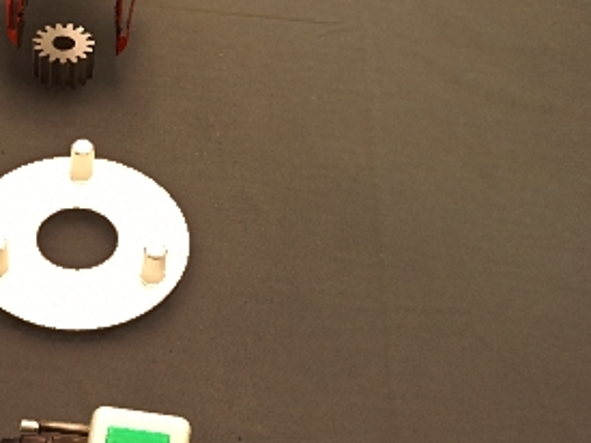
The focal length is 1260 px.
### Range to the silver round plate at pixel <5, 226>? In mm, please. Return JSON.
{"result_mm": 765}

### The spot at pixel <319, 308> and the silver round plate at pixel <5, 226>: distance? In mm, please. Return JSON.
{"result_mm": 199}

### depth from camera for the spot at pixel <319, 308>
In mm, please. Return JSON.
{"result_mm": 771}

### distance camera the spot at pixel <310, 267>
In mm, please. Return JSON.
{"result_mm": 791}

